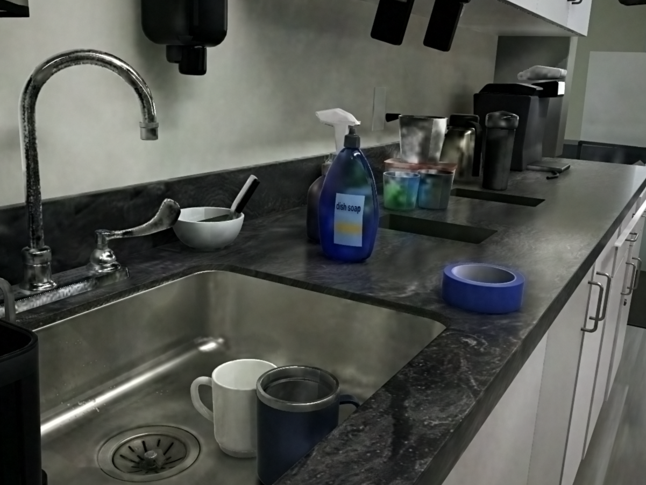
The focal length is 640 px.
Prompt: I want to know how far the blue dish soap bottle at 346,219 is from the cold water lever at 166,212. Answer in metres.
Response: 0.27

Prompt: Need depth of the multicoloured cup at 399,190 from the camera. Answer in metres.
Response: 1.40

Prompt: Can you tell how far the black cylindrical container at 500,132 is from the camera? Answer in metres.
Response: 1.69

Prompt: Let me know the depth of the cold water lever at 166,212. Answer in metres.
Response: 0.90

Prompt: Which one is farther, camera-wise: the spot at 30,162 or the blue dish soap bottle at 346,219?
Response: blue dish soap bottle at 346,219

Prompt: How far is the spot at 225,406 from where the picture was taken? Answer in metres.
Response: 0.72

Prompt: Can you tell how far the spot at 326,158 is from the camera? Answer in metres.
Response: 1.49

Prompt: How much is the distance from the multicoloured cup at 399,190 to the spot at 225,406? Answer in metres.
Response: 0.80

